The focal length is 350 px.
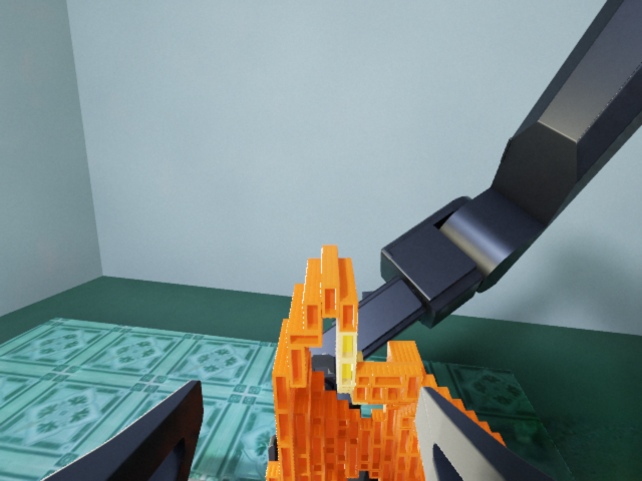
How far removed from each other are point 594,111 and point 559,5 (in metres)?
1.52

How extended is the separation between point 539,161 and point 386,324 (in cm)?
24.7

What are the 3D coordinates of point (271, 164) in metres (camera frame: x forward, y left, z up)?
(1.800, 0.257, 0.393)

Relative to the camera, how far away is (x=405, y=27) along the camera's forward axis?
5.004ft

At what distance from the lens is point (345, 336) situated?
139mm

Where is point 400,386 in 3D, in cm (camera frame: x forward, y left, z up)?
(14.3, -3.3, -6.0)

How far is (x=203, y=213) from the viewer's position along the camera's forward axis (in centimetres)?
195.0

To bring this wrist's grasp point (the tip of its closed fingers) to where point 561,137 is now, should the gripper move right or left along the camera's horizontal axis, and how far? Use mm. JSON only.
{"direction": "right", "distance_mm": 243}

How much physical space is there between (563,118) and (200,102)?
71.07 inches

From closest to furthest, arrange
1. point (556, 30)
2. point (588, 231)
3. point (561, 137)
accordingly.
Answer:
1. point (561, 137)
2. point (556, 30)
3. point (588, 231)

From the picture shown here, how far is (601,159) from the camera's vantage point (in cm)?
35.1

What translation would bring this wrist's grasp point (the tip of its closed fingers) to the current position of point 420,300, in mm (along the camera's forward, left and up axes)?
(319, -125, -25)

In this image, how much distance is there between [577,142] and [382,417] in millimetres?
322

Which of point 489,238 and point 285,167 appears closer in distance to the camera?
point 489,238

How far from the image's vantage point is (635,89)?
30.3cm

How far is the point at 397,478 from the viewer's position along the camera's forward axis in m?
0.21

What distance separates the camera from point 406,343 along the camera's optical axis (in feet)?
0.59

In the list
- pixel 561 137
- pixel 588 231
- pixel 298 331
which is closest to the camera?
pixel 298 331

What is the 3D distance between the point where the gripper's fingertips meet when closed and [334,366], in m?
0.21

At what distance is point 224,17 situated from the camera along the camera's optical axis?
1.68 meters

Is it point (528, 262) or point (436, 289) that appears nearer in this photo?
point (436, 289)

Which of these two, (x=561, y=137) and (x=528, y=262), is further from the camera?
(x=528, y=262)

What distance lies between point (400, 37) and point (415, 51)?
0.09 metres

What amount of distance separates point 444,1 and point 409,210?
903 millimetres

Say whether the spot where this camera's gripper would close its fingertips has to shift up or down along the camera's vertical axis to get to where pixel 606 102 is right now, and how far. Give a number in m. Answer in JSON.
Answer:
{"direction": "up", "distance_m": 0.172}

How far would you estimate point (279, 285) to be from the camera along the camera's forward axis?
1.95 m

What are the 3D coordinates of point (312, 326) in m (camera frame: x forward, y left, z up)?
(0.136, 0.003, -0.034)
